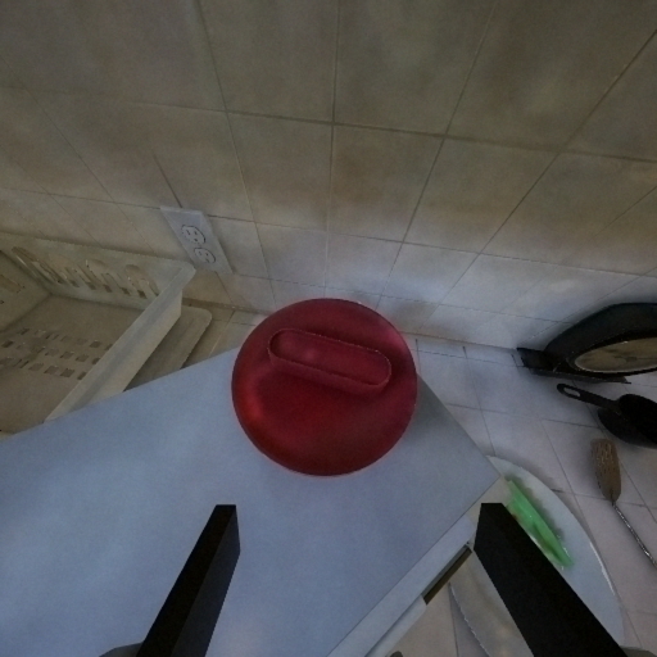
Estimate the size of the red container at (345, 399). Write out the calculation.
Physical size ≈ 11.6 cm
Edge pixels: (259, 451), (389, 322)
Size in the image = √((389 - 259)² + (451 - 322)²) = 183 px
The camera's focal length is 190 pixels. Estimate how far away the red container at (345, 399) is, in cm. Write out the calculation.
Depth = focal length × physical size / size in the image = 190 × 11.6 / 183 = 12.0 cm
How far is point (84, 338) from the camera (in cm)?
38.6
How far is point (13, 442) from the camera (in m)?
0.14
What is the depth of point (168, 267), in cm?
35.0
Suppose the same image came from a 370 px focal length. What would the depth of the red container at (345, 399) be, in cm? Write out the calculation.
Depth = focal length × physical size / size in the image = 370 × 11.6 / 183 = 23.5 cm
